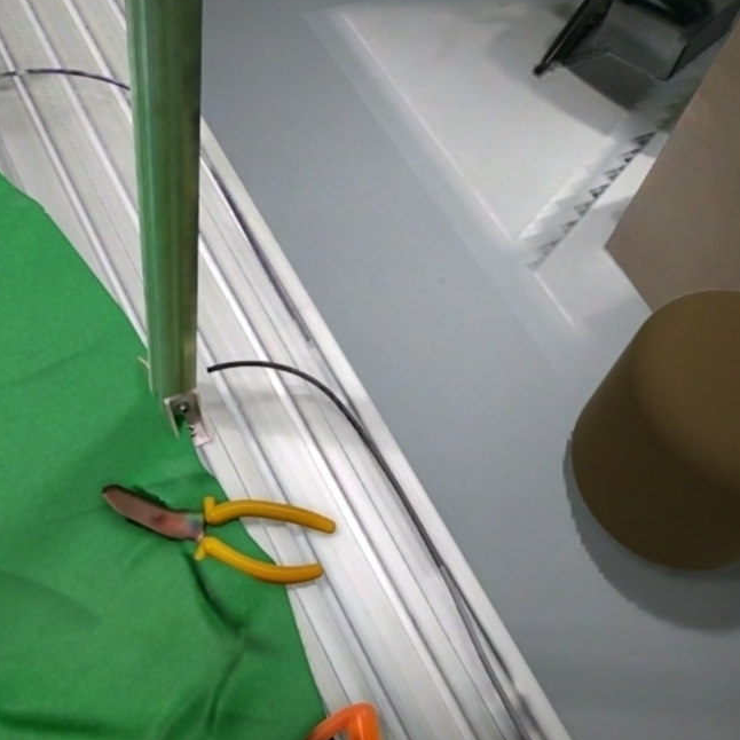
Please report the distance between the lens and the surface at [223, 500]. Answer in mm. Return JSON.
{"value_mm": 729}

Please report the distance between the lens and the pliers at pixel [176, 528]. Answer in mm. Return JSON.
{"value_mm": 701}

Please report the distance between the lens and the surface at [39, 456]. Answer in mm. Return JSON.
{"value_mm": 726}

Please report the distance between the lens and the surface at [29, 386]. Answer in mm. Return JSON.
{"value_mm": 757}

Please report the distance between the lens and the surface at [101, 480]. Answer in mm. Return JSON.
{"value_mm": 724}

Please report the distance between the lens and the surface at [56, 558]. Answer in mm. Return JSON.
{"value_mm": 686}

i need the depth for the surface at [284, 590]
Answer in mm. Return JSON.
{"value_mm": 700}

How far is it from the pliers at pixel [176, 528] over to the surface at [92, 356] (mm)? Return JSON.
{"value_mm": 176}

